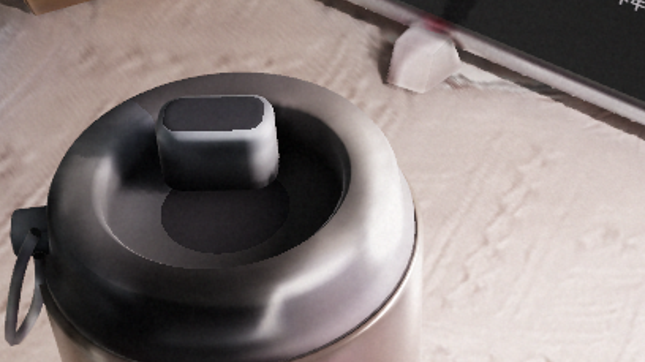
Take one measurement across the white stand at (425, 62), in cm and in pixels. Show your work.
Actual span: about 2.5 cm
Edge pixels: (393, 51), (455, 72)
Span in the image = sqrt((455 - 393)^2 + (72 - 51)^2) = 65 px
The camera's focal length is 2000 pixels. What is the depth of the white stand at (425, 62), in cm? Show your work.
Depth = focal length * actual span / span in the image = 2000 * 2.5 / 65 = 76.9 cm
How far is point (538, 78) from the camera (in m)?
0.73
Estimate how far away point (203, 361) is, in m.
0.43
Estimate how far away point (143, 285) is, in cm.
43.0
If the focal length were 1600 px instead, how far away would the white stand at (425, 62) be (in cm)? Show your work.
Depth = focal length * actual span / span in the image = 1600 * 2.5 / 65 = 61.5 cm
